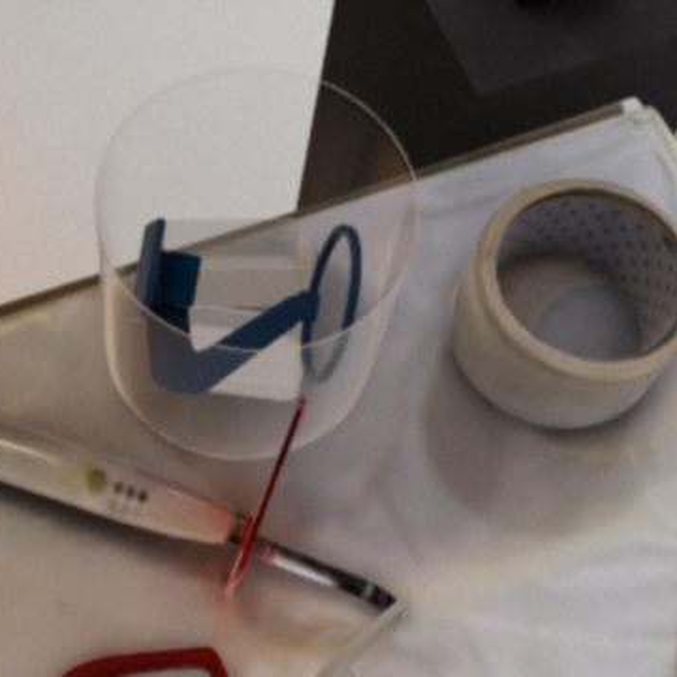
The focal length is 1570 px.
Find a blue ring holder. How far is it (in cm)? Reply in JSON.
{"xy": [275, 322], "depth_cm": 62.6}
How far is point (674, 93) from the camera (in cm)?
79.5
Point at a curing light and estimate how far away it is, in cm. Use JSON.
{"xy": [162, 493], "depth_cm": 59.1}
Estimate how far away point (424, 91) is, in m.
0.781
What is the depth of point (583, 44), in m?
0.738
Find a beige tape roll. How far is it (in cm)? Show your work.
Position in the image: (482, 324)
Opposite edges: (519, 418), (633, 190)
Apparent span = √((633 - 519)² + (418 - 190)²) = 255 px
True span ≈ 10.4 cm
Depth = focal length × true span / apparent span = 1570 × 10.4 / 255 = 64.0 cm
